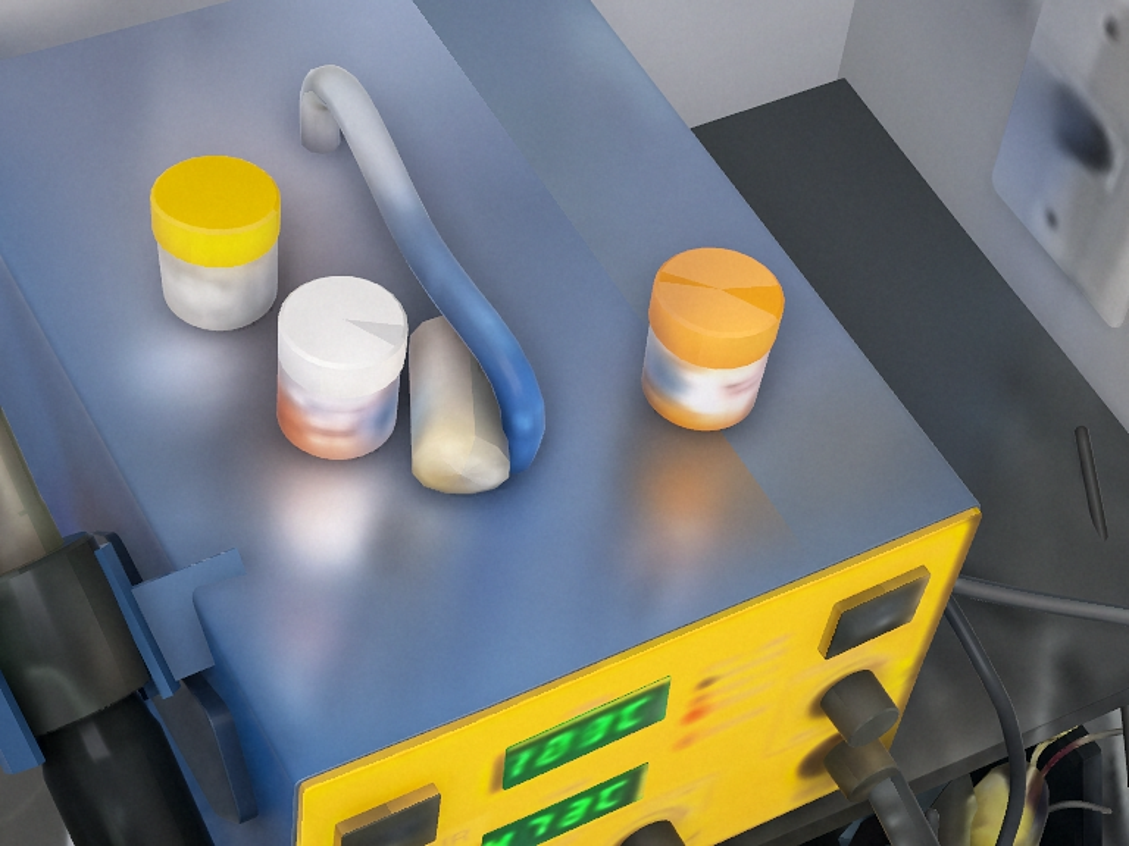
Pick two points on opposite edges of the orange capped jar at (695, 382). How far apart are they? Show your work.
Physical size ≈ 3.0 cm
Endpoints: (642, 372), (756, 394)
Size in pixels = √((756 − 642)² + (394 − 372)²) = 116 px
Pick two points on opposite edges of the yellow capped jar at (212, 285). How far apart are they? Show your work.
Physical size ≈ 2.9 cm
Endpoints: (163, 287), (277, 284)
Size in pixels = √((277 − 163)² + (287 − 284)²) = 114 px
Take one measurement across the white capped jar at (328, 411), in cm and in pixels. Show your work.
Physical size ≈ 2.9 cm
Endpoints: (276, 404), (395, 420)
Size in pixels = √((395 − 276)² + (420 − 404)²) = 120 px
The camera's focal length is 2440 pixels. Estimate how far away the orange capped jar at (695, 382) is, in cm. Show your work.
Depth = focal length × physical size / size in pixels = 2440 × 3.0 / 116 = 63.1 cm
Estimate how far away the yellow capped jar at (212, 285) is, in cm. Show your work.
Depth = focal length × physical size / size in pixels = 2440 × 2.9 / 114 = 62.1 cm
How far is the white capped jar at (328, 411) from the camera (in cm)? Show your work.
Depth = focal length × physical size / size in pixels = 2440 × 2.9 / 120 = 59.0 cm
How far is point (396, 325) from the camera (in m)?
0.58
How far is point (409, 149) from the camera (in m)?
0.67
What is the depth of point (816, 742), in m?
0.67
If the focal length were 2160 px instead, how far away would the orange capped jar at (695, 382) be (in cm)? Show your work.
Depth = focal length × physical size / size in pixels = 2160 × 3.0 / 116 = 55.9 cm
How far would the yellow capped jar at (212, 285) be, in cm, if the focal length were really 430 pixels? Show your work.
Depth = focal length × physical size / size in pixels = 430 × 2.9 / 114 = 10.9 cm
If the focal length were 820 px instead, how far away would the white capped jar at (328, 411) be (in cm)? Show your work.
Depth = focal length × physical size / size in pixels = 820 × 2.9 / 120 = 19.8 cm
